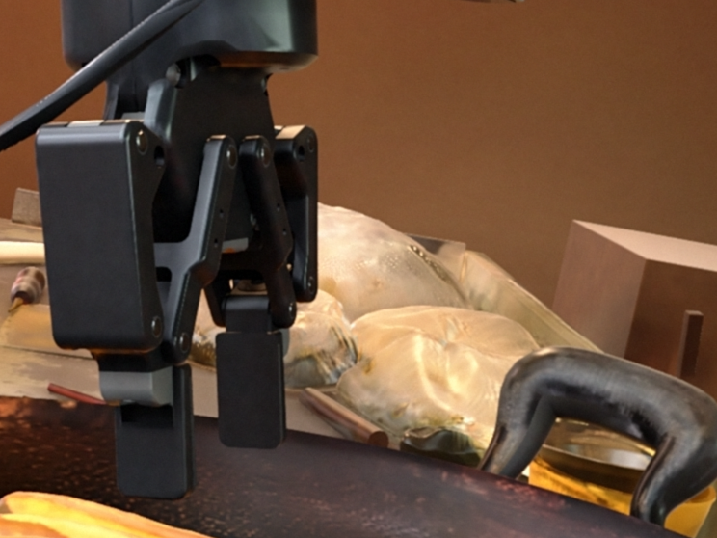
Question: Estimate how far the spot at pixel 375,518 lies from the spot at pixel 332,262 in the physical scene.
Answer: 880 mm

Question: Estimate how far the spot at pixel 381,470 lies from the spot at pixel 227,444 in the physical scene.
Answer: 255 mm

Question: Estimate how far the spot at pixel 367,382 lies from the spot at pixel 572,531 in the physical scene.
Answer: 596 mm

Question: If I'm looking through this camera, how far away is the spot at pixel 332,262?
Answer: 1568 mm

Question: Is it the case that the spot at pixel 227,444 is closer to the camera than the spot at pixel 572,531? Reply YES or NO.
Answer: YES

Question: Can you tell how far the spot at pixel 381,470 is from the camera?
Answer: 709 mm

